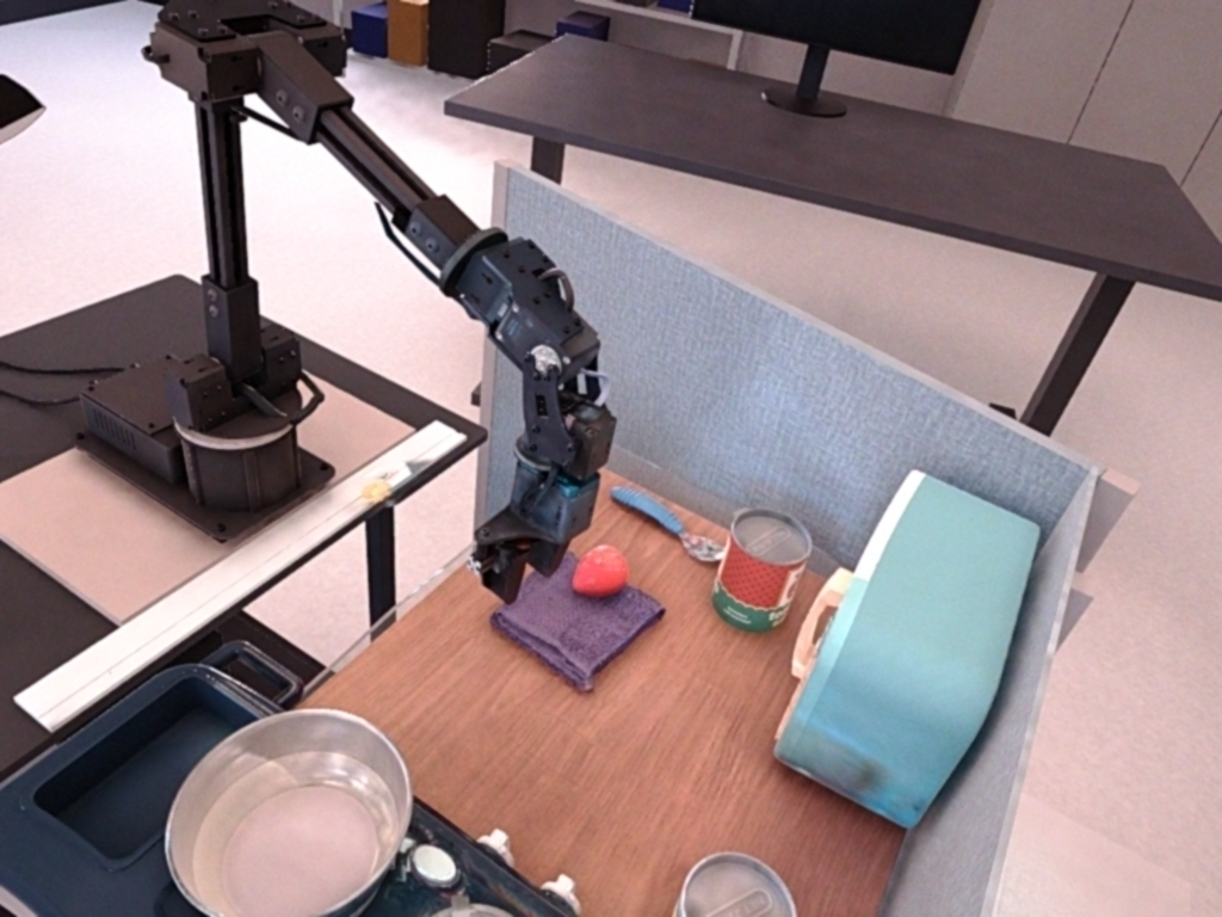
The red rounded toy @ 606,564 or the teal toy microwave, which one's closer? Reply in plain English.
That's the teal toy microwave.
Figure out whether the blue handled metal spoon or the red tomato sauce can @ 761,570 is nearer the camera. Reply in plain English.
The red tomato sauce can, by the look of it.
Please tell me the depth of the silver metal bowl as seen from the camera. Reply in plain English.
Around 48.6 cm.
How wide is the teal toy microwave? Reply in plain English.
Best guess: 13.1 cm.
